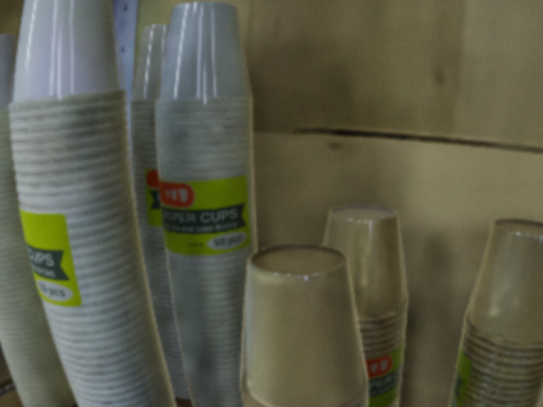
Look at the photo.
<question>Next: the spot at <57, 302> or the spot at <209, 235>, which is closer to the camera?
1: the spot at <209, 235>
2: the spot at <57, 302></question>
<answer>2: the spot at <57, 302></answer>
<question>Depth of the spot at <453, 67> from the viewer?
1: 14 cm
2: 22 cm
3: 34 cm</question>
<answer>2: 22 cm</answer>
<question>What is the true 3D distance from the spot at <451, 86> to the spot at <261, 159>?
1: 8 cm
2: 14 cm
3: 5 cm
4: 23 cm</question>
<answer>2: 14 cm</answer>
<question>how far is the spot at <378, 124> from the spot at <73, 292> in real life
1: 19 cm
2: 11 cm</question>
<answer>1: 19 cm</answer>
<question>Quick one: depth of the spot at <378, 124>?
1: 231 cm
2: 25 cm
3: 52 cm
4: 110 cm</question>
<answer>2: 25 cm</answer>
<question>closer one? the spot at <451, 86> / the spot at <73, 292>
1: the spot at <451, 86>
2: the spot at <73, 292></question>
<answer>2: the spot at <73, 292></answer>
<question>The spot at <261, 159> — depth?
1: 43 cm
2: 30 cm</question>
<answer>2: 30 cm</answer>
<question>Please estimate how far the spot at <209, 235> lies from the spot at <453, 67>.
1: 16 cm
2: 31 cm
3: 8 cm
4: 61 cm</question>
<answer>1: 16 cm</answer>
